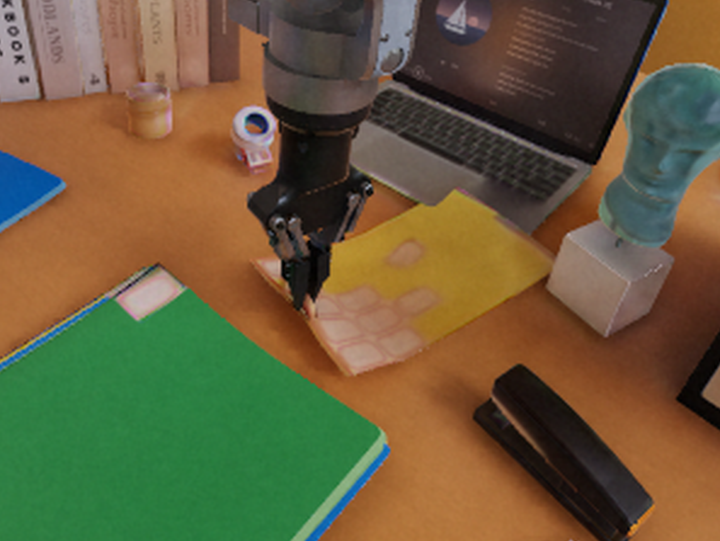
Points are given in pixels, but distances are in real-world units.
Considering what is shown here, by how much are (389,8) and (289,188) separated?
0.150 m

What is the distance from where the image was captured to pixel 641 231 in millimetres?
545

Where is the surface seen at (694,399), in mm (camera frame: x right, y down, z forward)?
(258, 94, 547)

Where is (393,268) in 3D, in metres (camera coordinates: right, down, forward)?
(0.030, -0.007, 0.633)

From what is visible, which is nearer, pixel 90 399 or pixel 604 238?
pixel 90 399

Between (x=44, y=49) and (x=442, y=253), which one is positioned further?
(x=44, y=49)

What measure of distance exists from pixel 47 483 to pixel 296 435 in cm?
15.8

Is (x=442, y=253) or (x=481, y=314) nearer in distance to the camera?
(x=481, y=314)

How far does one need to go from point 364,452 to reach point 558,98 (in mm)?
527

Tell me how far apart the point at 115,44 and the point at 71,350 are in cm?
45.9

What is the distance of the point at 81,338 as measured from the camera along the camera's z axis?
489 mm

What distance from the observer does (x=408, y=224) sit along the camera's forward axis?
26.75 inches

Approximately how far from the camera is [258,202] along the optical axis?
0.442m

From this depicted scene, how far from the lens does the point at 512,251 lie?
2.178 ft

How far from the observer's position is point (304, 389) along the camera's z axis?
489 mm

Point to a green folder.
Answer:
(64,532)

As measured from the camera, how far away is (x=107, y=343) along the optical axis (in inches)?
19.36

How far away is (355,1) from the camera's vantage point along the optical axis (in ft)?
1.113
